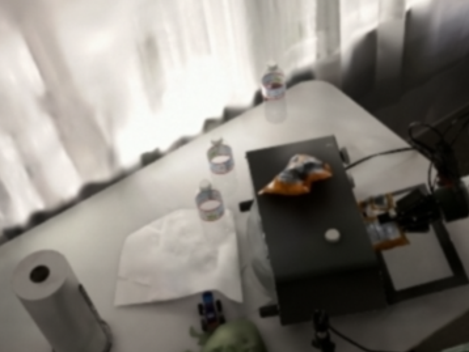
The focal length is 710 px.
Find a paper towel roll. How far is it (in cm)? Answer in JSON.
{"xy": [66, 333], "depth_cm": 144.7}
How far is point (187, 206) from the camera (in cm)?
181.3
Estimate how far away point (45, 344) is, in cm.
161.8
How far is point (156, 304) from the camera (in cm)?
163.4
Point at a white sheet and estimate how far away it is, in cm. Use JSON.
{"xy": [174, 270], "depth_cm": 167.1}
